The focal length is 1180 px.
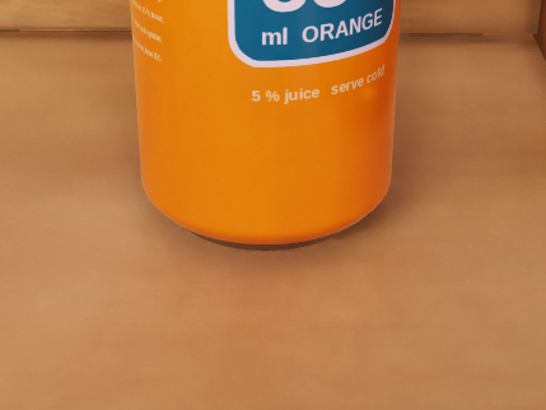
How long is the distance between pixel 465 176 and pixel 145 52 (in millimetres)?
103

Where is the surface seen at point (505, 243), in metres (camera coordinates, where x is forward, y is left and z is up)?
(0.300, -0.059, -0.010)

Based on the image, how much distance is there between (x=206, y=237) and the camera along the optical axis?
0.300m

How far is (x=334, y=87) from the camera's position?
27.2cm

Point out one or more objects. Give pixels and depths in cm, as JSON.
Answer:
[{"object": "orange soda can", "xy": [270, 85], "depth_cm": 26.7}]

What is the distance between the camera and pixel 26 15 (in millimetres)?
431

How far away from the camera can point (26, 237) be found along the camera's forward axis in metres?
0.303

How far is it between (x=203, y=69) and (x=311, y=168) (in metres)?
0.035

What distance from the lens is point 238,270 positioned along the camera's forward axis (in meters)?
0.289

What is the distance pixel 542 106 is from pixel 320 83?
13.0 cm

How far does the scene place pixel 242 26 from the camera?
26.1 cm

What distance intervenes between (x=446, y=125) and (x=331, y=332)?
11.8 centimetres

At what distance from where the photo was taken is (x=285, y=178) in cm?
27.9

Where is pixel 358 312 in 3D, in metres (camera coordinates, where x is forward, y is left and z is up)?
(0.273, -0.020, -0.025)

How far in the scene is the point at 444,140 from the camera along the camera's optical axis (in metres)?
0.354
